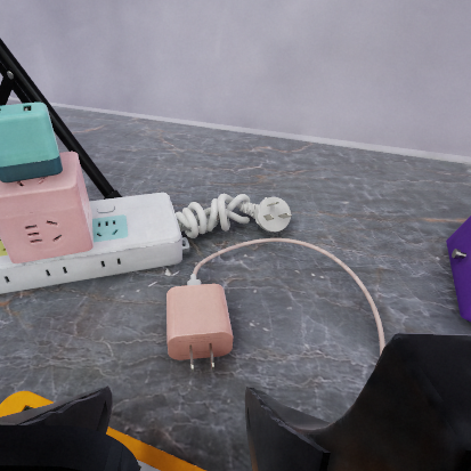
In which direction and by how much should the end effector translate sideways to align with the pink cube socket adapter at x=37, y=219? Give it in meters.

0.107 m left

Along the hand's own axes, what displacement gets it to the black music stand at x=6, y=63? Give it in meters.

0.167 m left, 0.121 m up, 0.235 m forward

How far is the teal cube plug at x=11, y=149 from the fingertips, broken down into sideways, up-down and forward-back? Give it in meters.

0.114 m left, 0.066 m up, 0.122 m forward

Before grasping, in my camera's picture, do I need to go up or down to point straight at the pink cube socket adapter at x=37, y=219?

up

